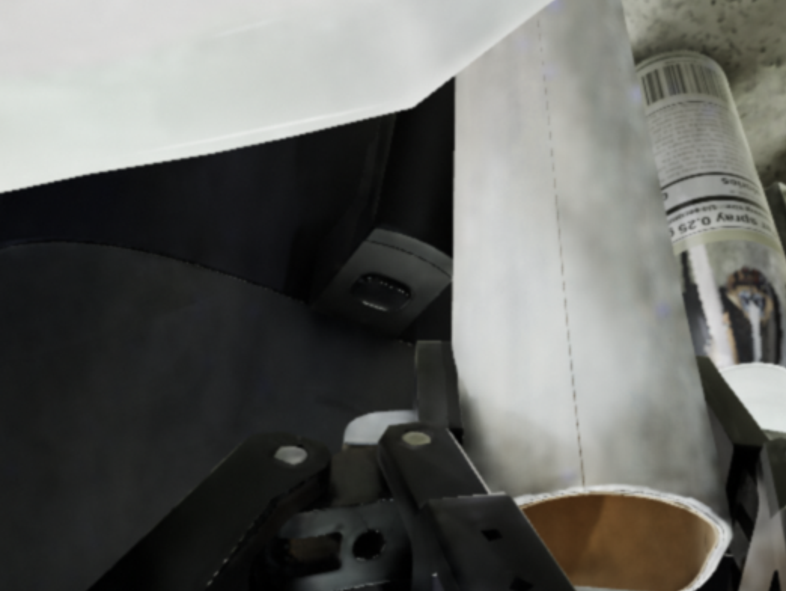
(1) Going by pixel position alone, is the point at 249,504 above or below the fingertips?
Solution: below
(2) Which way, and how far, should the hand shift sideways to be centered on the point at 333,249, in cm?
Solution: left by 5.7 centimeters
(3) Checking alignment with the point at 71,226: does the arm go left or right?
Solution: left
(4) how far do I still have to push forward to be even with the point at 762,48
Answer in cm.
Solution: about 24.1 centimeters
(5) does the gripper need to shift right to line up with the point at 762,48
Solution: yep
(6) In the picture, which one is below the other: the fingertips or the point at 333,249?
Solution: the fingertips
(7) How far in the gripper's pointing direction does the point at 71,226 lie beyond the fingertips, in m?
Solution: about 0.104 meters
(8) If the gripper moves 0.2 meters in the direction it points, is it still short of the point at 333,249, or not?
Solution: nope
